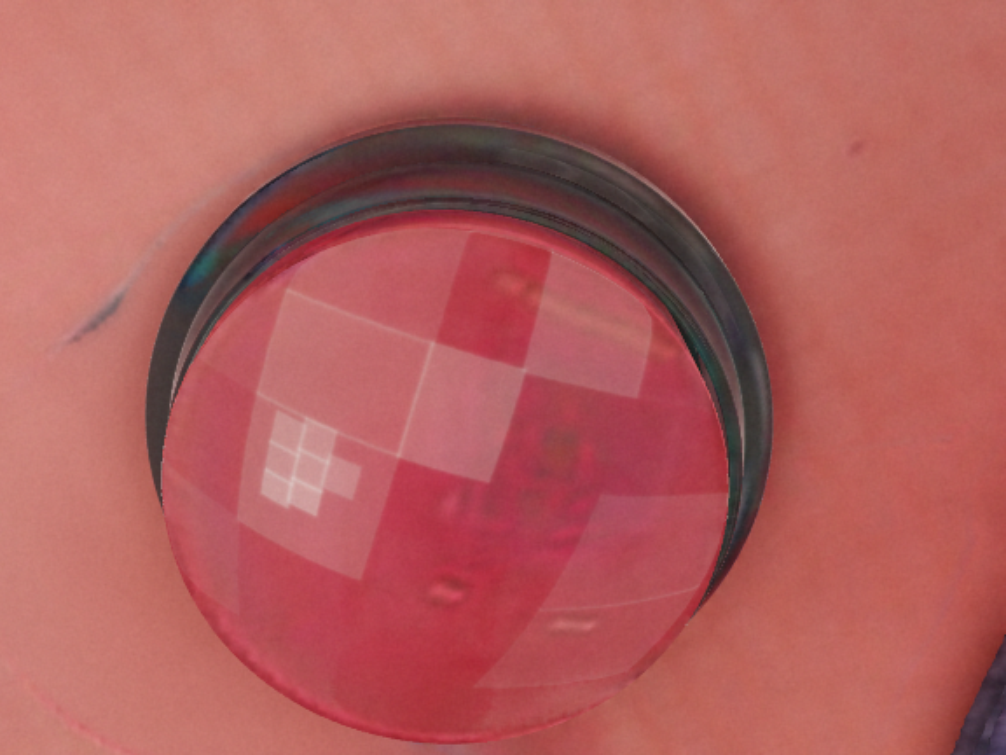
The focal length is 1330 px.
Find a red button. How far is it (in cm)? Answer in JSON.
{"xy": [505, 467], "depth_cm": 15.6}
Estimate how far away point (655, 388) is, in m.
0.155
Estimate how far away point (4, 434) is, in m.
0.204
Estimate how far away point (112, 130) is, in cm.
18.6
